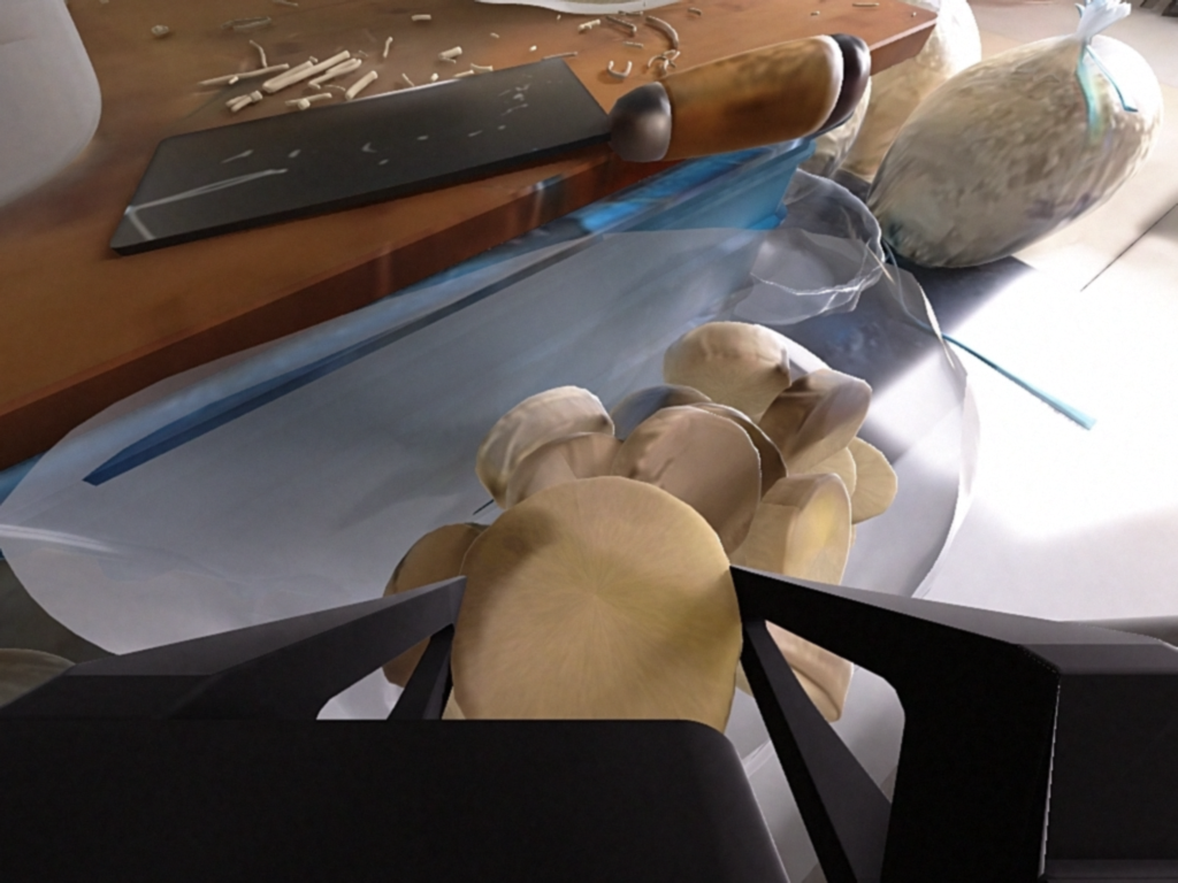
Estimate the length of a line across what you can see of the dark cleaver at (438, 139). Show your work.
Actual size ≈ 27.5 cm
Endpoints: (134, 192), (870, 66)
Size in the image = √((870 − 134)² + (192 − 66)²) = 747 px
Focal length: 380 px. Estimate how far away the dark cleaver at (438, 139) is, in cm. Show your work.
Depth = focal length × actual size / size in the image = 380 × 27.5 / 747 = 14.0 cm
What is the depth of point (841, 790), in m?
0.070
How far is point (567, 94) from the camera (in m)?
0.162
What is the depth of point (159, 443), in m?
0.106
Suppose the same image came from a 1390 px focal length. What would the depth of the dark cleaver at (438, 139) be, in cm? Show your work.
Depth = focal length × actual size / size in the image = 1390 × 27.5 / 747 = 51.2 cm
